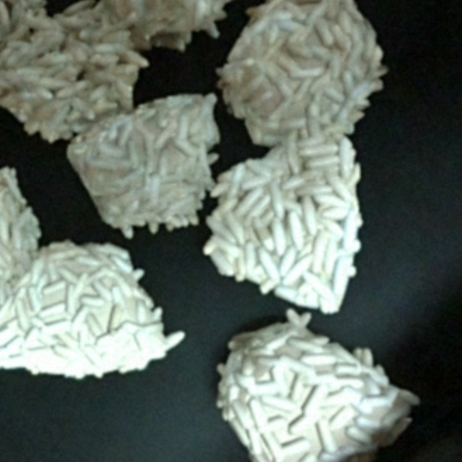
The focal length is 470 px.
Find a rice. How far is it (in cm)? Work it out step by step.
Pixel: (84, 89)
Edge pixels: (28, 134), (110, 11)
Apparent span = sqrt((110 - 28)^2 + (134 - 11)^2) = 148 px
Actual span: about 2.8 cm
Distance from the camera = focal length * actual span / apparent span = 470 * 2.8 / 148 = 8.9 cm
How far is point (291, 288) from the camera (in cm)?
7.6
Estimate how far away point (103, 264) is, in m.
0.083
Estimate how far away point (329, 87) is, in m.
0.073
